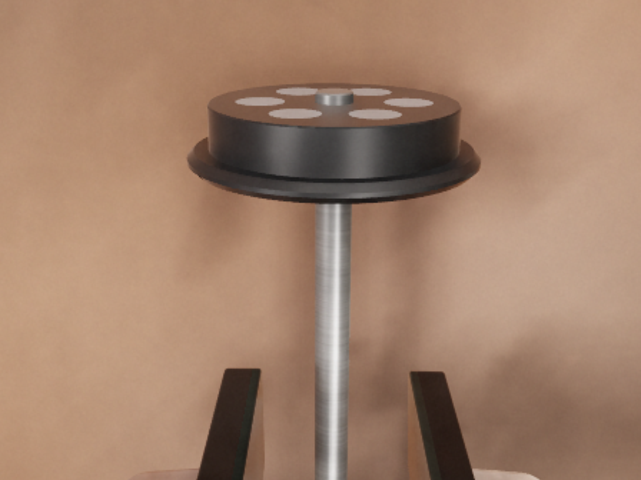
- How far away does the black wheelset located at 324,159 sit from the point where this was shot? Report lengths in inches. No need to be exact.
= 5
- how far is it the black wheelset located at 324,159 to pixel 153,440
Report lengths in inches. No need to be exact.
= 4
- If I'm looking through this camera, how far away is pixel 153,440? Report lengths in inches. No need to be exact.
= 8
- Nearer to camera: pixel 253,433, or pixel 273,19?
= pixel 253,433
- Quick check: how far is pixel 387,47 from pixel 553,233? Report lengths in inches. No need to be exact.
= 2
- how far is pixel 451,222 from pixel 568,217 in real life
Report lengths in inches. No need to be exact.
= 1
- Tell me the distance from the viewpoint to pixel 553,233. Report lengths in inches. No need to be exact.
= 7
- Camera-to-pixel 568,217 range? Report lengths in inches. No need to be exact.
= 7
